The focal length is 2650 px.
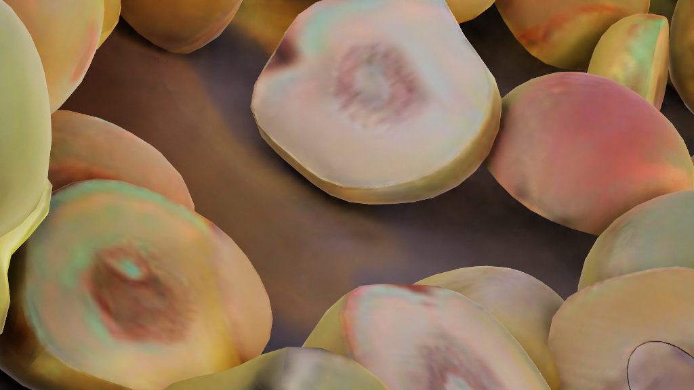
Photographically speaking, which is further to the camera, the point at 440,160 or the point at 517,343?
the point at 440,160

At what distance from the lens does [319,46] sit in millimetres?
683

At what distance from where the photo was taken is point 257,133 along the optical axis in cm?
69.2

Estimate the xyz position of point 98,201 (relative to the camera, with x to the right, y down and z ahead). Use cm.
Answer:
(-5.4, 0.1, 58.0)

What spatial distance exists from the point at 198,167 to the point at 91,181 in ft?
0.285

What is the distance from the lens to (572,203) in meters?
0.669

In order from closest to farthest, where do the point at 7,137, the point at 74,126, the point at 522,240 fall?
the point at 7,137, the point at 74,126, the point at 522,240

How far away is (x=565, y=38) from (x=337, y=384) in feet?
0.789

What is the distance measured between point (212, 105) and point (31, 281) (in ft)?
0.474

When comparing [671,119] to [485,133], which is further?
[671,119]

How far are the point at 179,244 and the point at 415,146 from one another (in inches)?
3.95

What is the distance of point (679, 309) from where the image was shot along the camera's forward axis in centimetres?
61.2

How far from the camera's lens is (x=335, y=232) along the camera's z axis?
673 mm

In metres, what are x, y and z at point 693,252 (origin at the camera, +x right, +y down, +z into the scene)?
(0.084, 0.014, 0.643)

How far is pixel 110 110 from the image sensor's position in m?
0.669

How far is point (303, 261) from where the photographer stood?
2.156ft

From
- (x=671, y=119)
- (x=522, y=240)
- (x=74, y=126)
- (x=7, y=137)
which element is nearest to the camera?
(x=7, y=137)

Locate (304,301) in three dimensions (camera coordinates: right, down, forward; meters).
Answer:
(-0.010, 0.026, 0.644)

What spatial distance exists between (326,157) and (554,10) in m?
0.103

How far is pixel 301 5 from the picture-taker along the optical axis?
753 mm

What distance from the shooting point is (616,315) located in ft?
2.026

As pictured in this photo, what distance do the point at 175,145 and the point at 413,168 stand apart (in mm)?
60

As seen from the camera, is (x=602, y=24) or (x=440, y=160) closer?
(x=440, y=160)
